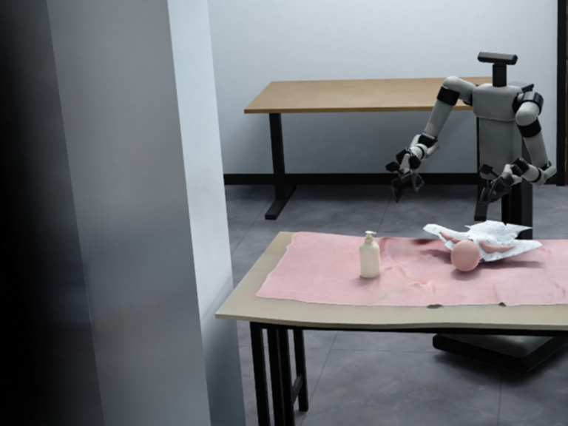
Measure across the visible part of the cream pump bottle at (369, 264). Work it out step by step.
Real size ~ 13.2 cm
Opposite edges: (368, 243), (370, 277)
Size in the image = sqrt((370 - 368)**2 + (277 - 243)**2) = 34 px
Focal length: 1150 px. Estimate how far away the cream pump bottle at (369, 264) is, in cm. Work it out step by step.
Depth = focal length * real size / size in the image = 1150 * 13.2 / 34 = 446.5 cm
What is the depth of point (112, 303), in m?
4.63
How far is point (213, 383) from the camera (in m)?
4.21
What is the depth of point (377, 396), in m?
4.97
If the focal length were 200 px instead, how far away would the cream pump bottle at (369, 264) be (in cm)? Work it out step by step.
Depth = focal length * real size / size in the image = 200 * 13.2 / 34 = 77.6 cm
